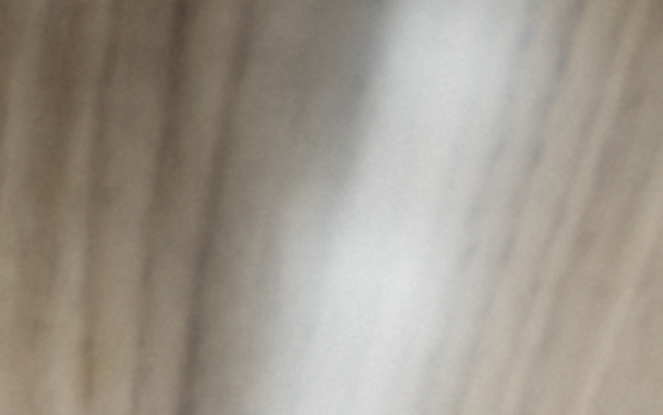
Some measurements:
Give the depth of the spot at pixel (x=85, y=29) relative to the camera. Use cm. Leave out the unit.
12.6

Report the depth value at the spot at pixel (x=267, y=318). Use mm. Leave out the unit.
140

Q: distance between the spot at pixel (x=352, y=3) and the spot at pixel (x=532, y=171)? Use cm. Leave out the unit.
3.1

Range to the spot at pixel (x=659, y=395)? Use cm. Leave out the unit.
14.8

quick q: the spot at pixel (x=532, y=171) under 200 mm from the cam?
Yes.

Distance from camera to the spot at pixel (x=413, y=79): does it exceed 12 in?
No.

